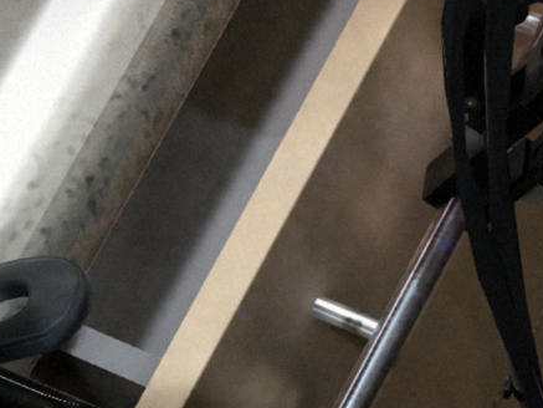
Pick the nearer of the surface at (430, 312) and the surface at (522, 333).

The surface at (522, 333)

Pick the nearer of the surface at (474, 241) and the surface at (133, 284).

The surface at (474, 241)

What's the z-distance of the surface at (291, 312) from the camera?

Approx. 4.3 ft

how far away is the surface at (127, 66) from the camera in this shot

Approx. 4.3 ft

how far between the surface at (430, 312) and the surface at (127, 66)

Approx. 1.1 ft

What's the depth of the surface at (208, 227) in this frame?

Approx. 4.7 ft

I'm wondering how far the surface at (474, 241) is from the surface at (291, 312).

Approx. 0.6 ft

